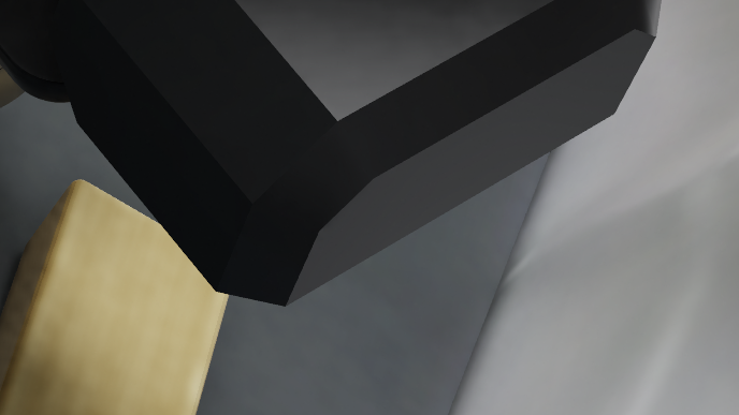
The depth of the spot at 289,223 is forty-two centimetres.
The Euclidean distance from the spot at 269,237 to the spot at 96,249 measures eleven centimetres.
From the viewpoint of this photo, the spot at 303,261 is forty-two centimetres away.
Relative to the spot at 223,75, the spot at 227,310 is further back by fifteen centimetres.
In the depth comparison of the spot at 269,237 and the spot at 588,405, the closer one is the spot at 269,237.
